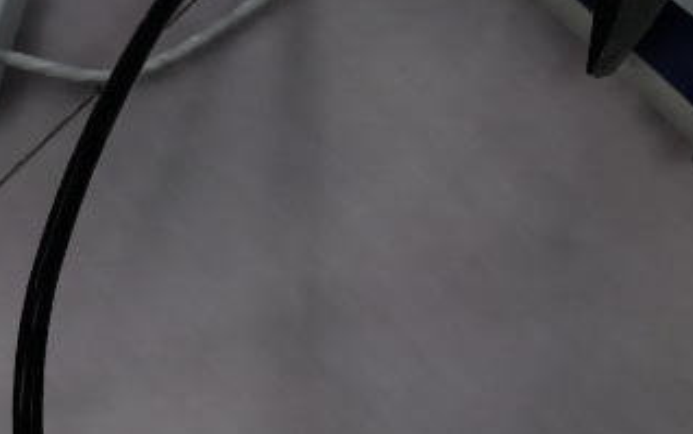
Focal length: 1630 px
Query: What's the z-distance of point 556,208 from the camera?
Result: 433 mm
Query: How far is point 201,254 from me, looking through this camera?
Result: 444 mm
Query: Estimate, in the real 3D scene, the distance from point 369,217 to point 681,206.
Result: 83 mm
Query: Let me know the depth of point 369,217.
Result: 441 mm
Query: What's the straight distance from point 201,254 over to point 556,208?
Result: 97 mm
